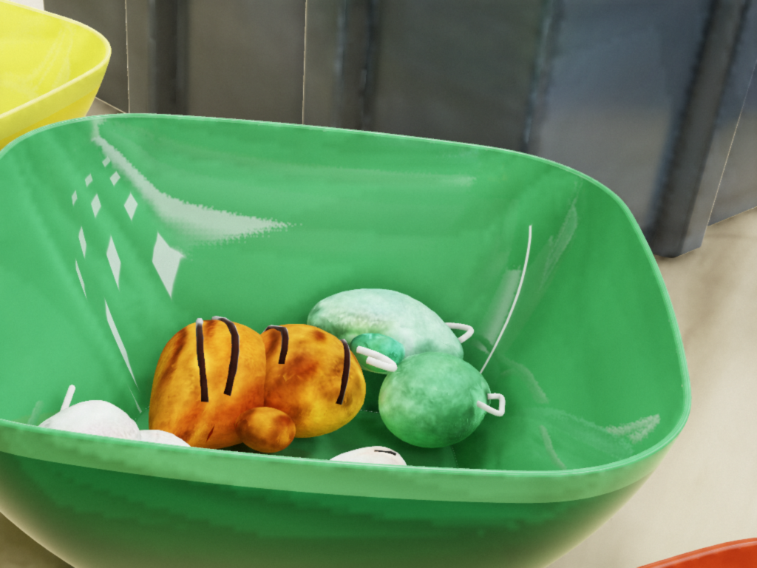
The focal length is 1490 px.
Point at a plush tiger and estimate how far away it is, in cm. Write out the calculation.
Position in the image: (209, 371)
Edge pixels: (153, 376), (365, 396)
Size in the image = sqrt((365 - 153)^2 + (396 - 376)^2) = 213 px
Real size ≈ 6.3 cm
Distance = focal length * real size / size in the image = 1490 * 6.3 / 213 = 44.1 cm
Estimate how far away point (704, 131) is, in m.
0.599
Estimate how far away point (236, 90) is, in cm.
64.2
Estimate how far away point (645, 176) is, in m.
0.598
